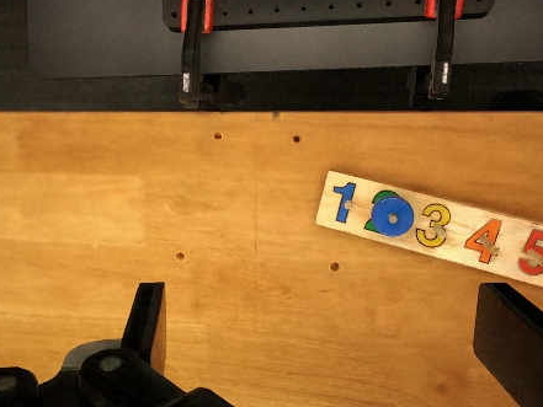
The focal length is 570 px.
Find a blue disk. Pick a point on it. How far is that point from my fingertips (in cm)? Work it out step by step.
Where the fingertips would meet: pixel (313, 296), depth ~ 16.9 cm
Blue disk: pixel (388, 204), depth ~ 51.9 cm
Forward = object depth - fingertip depth = 51.9 - 16.9 = 35.0 cm
Right of the fingertips ~ 12.6 cm
Down from the fingertips ~ 0.0 cm
Distance = sqrt(forward**2 + right**2 + down**2) = sqrt(35.0**2 + 12.6**2 + 0.0**2) = 37.2 cm
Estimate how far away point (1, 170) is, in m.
0.64
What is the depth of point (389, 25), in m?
0.53
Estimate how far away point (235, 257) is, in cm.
58.0
